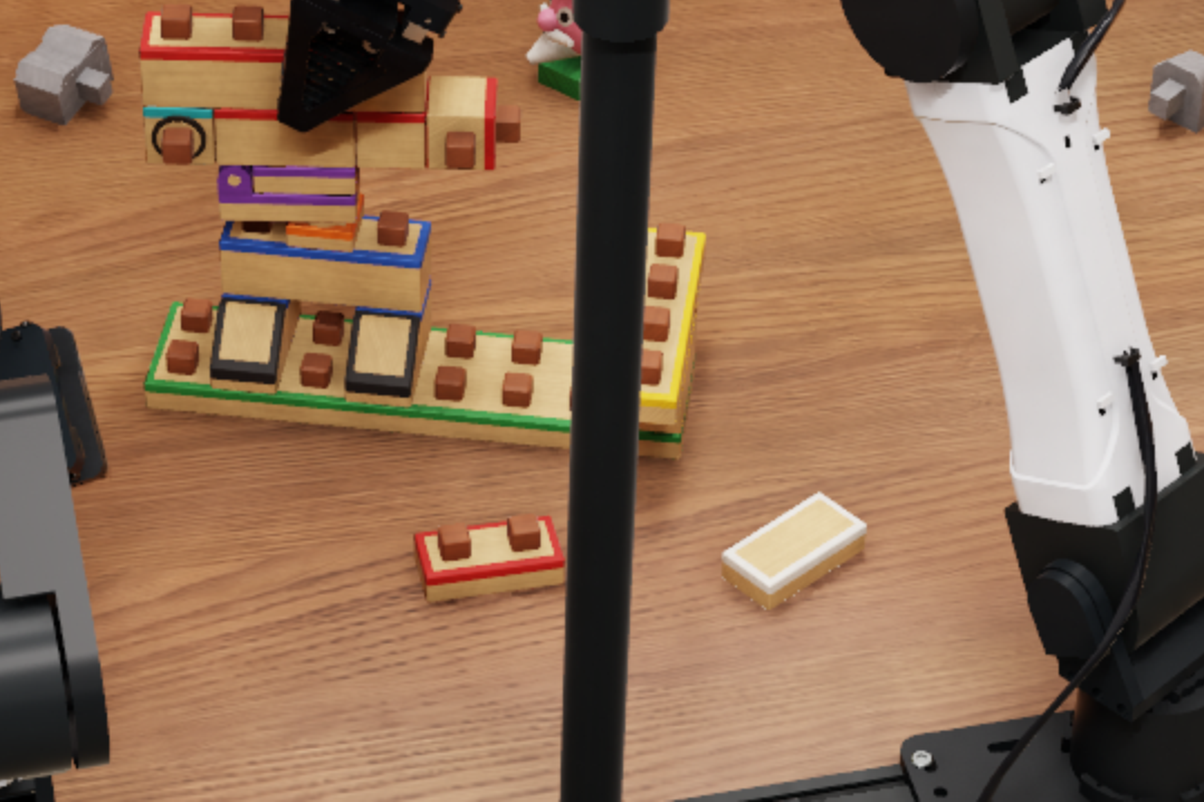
[INFO] the wooden block at pixel (x=470, y=132) width estimate (m): 0.04
[INFO] the long red-edged brick at pixel (x=224, y=70) ↔ the green-edged baseplate at pixel (x=521, y=403) distance (m): 0.22
[INFO] distance from the wooden block at pixel (x=470, y=132) to the flat rectangular block at pixel (x=814, y=523) (m): 0.24
[INFO] width across the flat rectangular block at pixel (x=814, y=523) (m): 0.03
